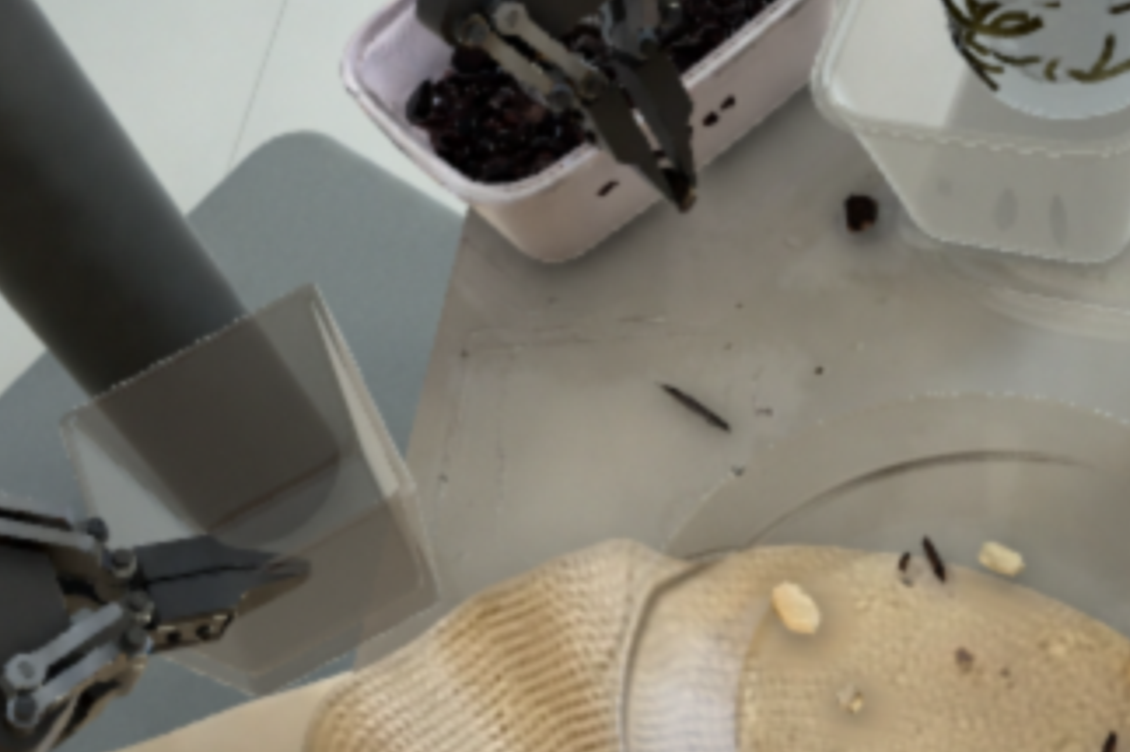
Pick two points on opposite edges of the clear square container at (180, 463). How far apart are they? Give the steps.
Real size ≈ 12.1 cm
Edge pixels: (178, 354), (337, 657)
Apparent size = sqrt((337 - 178)^2 + (657 - 354)^2) = 342 px
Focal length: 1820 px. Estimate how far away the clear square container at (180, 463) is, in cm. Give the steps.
Depth = focal length * real size / apparent size = 1820 * 12.1 / 342 = 64.4 cm
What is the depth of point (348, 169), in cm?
161.9
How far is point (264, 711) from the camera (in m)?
1.10
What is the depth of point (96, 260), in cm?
114.8
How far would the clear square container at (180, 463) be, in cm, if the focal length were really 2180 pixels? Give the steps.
Depth = focal length * real size / apparent size = 2180 * 12.1 / 342 = 77.1 cm
